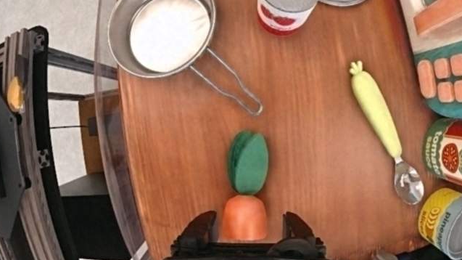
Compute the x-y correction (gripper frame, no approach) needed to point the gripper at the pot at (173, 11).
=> Left by 73 mm / up by 186 mm
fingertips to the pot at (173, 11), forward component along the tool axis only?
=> 31 mm
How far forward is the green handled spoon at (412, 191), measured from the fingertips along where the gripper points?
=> 32 mm
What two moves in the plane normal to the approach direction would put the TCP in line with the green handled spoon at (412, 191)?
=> Right by 165 mm / up by 12 mm
